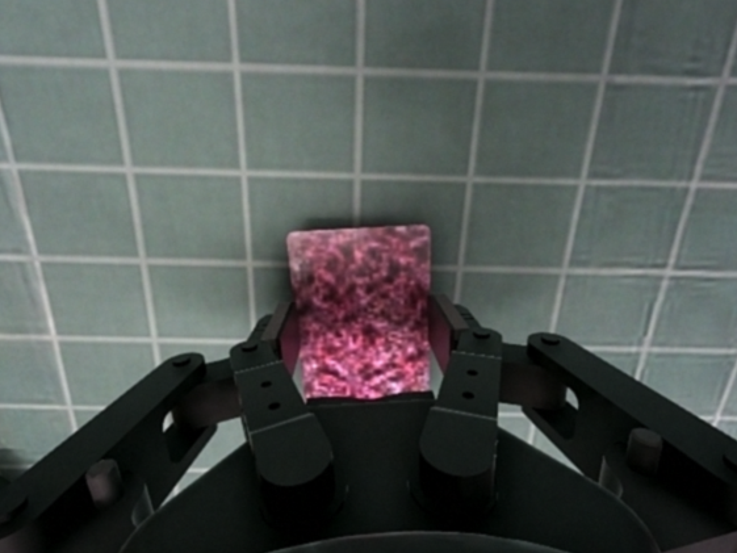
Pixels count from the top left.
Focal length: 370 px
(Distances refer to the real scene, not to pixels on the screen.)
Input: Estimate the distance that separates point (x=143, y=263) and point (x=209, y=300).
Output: 3.2 cm.
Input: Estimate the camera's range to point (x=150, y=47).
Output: 13.7 cm.
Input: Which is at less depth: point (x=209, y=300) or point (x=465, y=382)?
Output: Point (x=465, y=382).
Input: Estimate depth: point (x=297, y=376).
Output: 18.0 cm.
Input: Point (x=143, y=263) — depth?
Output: 16.1 cm.
